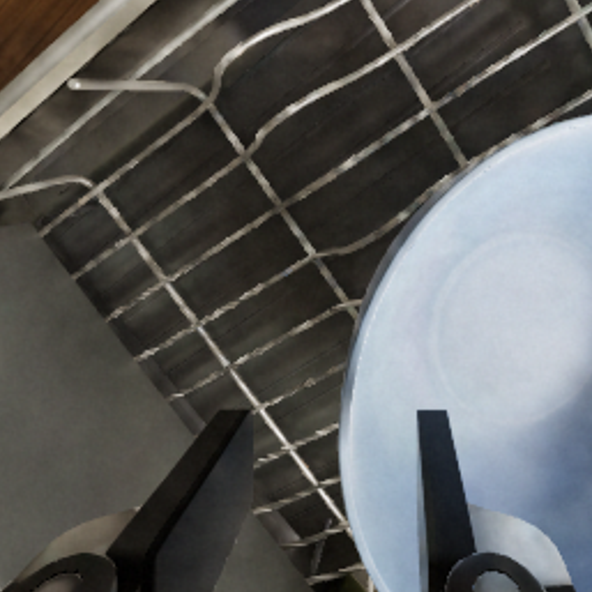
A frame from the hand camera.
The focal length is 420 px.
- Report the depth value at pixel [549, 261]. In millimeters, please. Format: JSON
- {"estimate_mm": 167}
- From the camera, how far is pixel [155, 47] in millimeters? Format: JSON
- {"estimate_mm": 162}
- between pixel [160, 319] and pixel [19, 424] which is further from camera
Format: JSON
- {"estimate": "pixel [160, 319]"}
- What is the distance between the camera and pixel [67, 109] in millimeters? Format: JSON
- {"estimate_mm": 181}
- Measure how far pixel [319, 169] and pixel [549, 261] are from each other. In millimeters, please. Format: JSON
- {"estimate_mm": 140}
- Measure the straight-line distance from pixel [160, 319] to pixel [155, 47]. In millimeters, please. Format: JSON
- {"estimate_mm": 208}
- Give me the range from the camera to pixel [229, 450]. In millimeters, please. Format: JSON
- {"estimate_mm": 95}
